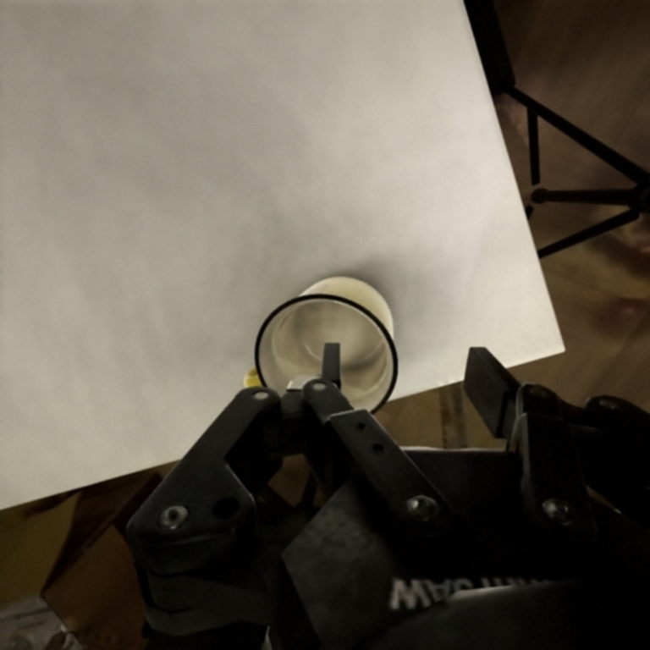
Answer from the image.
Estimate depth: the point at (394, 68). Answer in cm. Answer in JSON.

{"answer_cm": 26.2}

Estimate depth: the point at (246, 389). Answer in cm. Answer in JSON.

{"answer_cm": 12.1}

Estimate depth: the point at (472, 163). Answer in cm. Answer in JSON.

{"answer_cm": 27.1}

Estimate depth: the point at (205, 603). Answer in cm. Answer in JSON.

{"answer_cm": 7.4}

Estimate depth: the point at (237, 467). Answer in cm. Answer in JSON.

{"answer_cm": 9.7}

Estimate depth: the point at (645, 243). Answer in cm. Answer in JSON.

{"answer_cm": 90.4}

